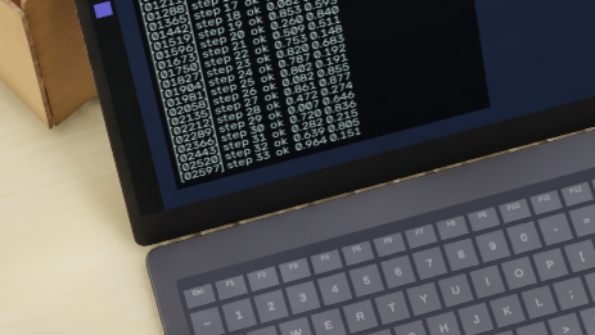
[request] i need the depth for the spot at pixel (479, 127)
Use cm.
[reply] Around 142 cm.
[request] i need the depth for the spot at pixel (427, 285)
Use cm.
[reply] Around 140 cm.
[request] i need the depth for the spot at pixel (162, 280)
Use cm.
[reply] Around 141 cm.
